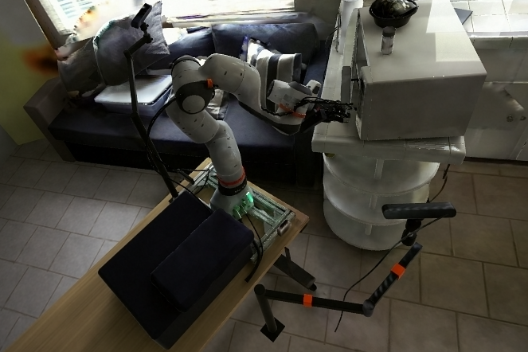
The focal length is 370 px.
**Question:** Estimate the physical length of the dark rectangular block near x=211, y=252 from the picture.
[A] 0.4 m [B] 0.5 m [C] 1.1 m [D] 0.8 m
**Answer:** [A]

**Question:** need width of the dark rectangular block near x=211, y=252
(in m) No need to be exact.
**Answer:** 0.2 m.

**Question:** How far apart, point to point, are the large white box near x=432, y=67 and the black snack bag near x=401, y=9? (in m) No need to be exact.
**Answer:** 0.3 m.

